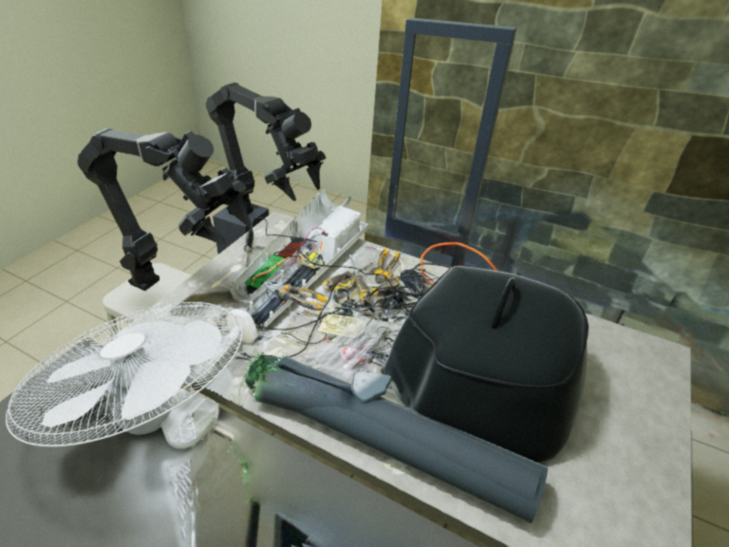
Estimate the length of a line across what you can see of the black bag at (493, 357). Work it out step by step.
Actual size ~ 35.2 cm
Edges: (463, 432), (527, 278)
Apparent size = sqrt((527 - 463)**2 + (432 - 278)**2) = 167 px
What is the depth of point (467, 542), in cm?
88.6
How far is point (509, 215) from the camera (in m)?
1.958
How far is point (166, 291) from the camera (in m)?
1.850
